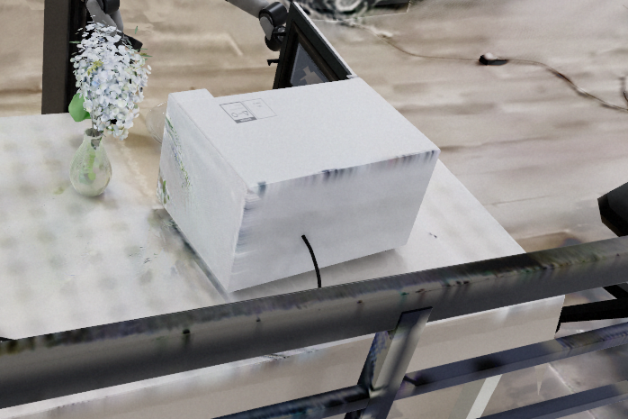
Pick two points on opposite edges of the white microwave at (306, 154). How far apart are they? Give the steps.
True size ~ 49.3 cm
Edge pixels: (189, 242), (382, 98)
Apparent size = sqrt((382 - 189)**2 + (242 - 98)**2) = 241 px
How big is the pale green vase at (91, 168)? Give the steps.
True size ~ 11.5 cm
Edge pixels: (81, 193), (102, 143)
Apparent size = sqrt((102 - 81)**2 + (193 - 143)**2) = 54 px
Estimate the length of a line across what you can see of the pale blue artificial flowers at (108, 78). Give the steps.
True size ~ 19.6 cm
Edge pixels: (106, 128), (112, 26)
Apparent size = sqrt((112 - 106)**2 + (128 - 26)**2) = 102 px
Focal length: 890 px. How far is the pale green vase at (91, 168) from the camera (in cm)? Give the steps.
Depth = focal length * true size / apparent size = 890 * 11.5 / 54 = 189.5 cm
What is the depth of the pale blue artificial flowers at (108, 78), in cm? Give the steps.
Depth = focal length * true size / apparent size = 890 * 19.6 / 102 = 171.0 cm
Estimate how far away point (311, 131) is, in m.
1.688
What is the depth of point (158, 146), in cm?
201.3
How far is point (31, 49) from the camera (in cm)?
370.9
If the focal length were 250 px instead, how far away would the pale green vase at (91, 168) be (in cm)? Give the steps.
Depth = focal length * true size / apparent size = 250 * 11.5 / 54 = 53.2 cm
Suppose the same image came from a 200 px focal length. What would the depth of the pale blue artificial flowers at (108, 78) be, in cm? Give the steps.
Depth = focal length * true size / apparent size = 200 * 19.6 / 102 = 38.4 cm
